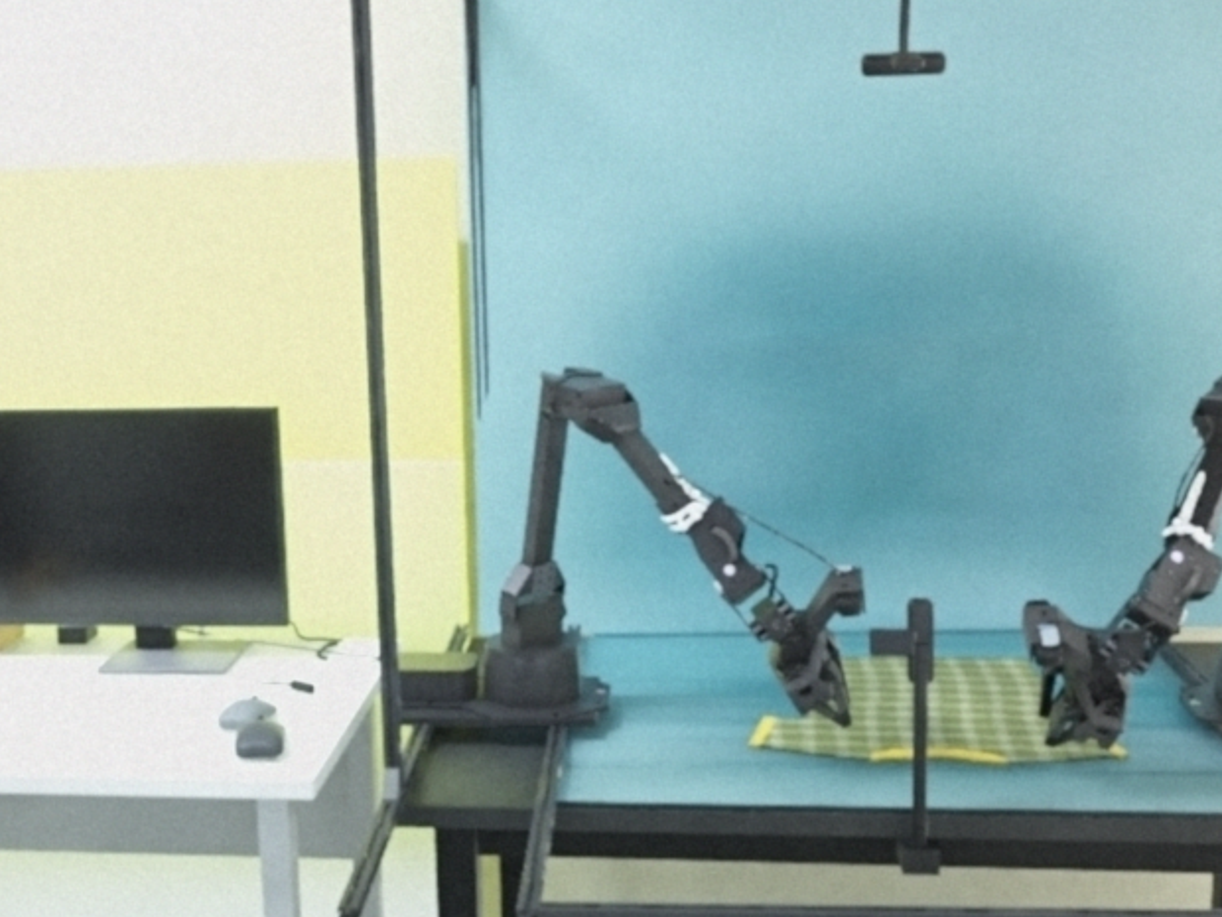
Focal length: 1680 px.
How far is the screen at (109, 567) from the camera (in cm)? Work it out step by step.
Physical size ≈ 39.7 cm
Endpoints: (108, 406), (111, 674)
Size in the image = √((111 - 108)² + (674 - 406)²) = 268 px
Depth = focal length · physical size / size in the image = 1680 · 39.7 / 268 = 248.9 cm
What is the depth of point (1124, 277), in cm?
242.7
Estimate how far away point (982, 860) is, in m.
1.931
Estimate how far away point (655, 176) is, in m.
2.484
